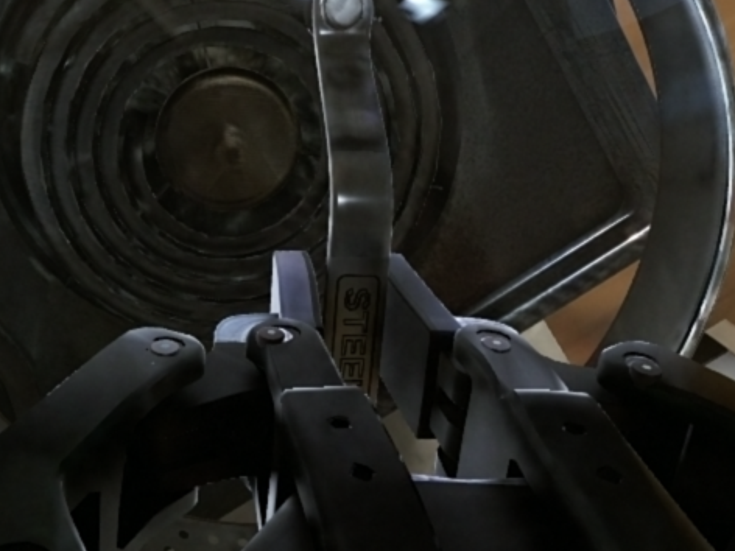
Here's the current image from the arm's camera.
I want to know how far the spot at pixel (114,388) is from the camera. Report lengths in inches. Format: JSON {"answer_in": 3.9}
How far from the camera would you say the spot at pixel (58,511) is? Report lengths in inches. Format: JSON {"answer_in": 3.2}
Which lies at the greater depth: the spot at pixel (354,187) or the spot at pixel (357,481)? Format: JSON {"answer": "spot at pixel (354,187)"}
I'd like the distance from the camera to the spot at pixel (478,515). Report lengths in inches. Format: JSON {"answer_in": 3.8}
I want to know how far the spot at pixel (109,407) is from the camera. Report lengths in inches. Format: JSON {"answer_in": 3.7}
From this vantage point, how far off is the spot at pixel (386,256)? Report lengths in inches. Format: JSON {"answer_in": 5.8}
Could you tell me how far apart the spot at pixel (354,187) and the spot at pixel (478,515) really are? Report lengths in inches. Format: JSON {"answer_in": 2.6}
